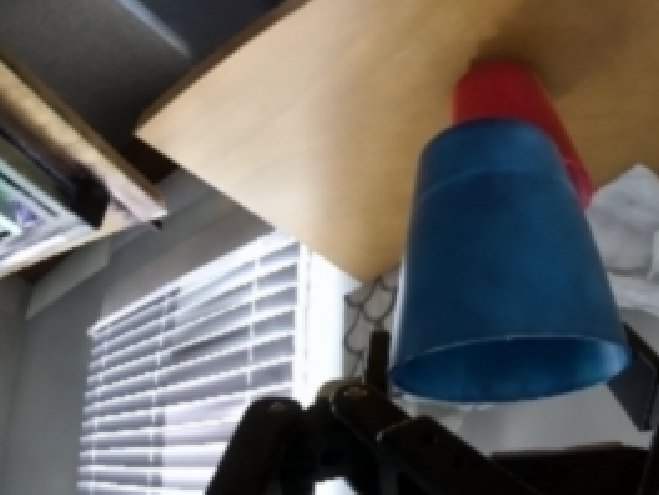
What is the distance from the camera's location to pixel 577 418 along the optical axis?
0.509 meters

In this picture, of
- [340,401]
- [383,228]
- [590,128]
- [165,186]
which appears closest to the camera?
[340,401]

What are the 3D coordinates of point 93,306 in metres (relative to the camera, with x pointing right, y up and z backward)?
(-0.855, -0.189, -1.590)

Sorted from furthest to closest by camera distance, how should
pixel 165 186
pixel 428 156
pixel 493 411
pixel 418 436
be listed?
pixel 165 186 > pixel 493 411 > pixel 428 156 > pixel 418 436

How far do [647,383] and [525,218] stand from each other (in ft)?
0.195

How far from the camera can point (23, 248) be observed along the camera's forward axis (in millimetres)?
443

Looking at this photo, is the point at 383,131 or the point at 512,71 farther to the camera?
the point at 383,131

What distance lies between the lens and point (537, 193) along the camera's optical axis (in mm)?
131

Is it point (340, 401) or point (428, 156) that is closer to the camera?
point (340, 401)

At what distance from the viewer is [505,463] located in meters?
0.082

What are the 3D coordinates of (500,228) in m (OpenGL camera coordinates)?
(0.046, 0.006, -0.125)

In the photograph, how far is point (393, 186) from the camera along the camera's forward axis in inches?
14.22

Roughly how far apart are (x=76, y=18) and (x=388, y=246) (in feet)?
3.424

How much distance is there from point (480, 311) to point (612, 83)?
22.8cm

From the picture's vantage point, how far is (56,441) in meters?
1.416

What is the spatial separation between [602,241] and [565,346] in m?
0.253

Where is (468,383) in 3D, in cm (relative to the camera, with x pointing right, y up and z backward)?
(5.2, -5.1, -17.1)

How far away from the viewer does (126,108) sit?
126.0cm

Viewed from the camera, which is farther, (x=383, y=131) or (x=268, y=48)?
(x=383, y=131)

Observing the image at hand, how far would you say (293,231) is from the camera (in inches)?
16.61

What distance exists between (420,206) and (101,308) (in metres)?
1.619

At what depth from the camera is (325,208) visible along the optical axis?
0.391 m

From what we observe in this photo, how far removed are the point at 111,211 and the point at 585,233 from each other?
445mm
